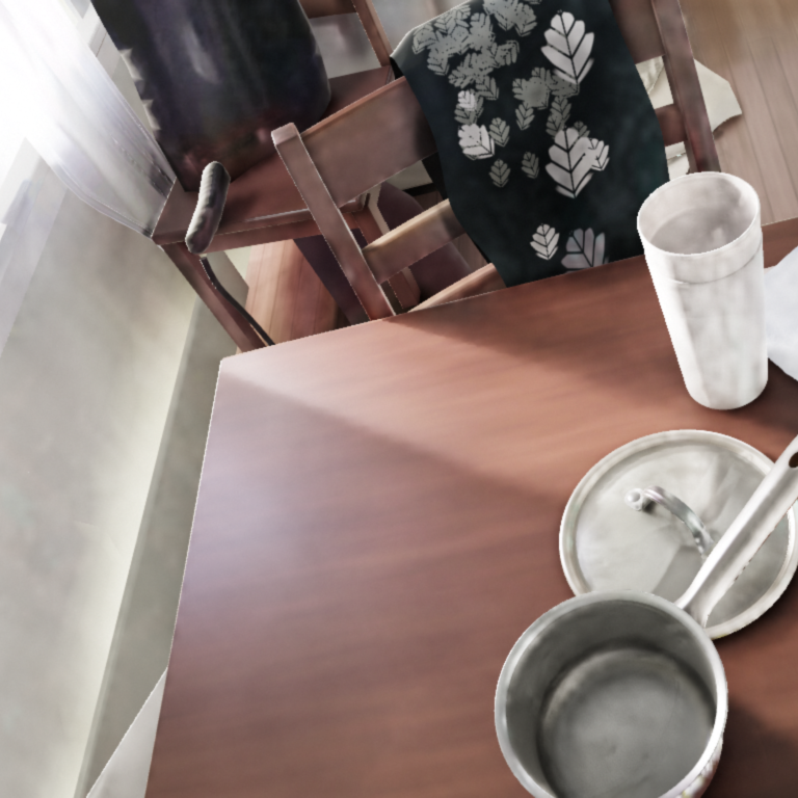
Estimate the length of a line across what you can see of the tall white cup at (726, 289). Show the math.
Actual span ≈ 8.2 cm
Opposite edges: (657, 294), (764, 287)
Span in the image = √((764 - 657)² + (294 - 287)²) = 107 px
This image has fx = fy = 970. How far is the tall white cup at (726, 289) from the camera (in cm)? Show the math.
Distance = focal length · actual span / span in the image = 970 · 8.2 / 107 = 74.3 cm
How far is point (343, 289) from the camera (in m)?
2.05
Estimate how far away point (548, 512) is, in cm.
83.2
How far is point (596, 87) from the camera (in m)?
0.97
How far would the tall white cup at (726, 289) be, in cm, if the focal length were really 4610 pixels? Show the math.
Distance = focal length · actual span / span in the image = 4610 · 8.2 / 107 = 353.3 cm
